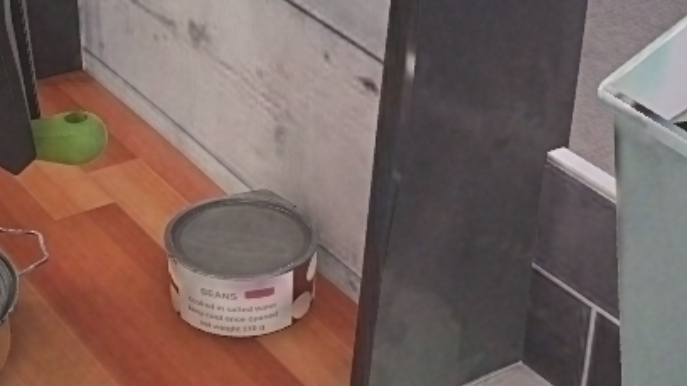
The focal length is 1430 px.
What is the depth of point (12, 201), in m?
0.665
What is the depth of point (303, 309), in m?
0.599
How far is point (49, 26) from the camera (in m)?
0.760
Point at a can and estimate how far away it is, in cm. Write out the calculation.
Location: (236, 307)
Opposite edges: (172, 296), (314, 294)
Size in the image = sqrt((314 - 172)^2 + (296 - 294)^2) = 142 px
Real size: about 5.9 cm
Distance = focal length * real size / size in the image = 1430 * 5.9 / 142 = 59.4 cm
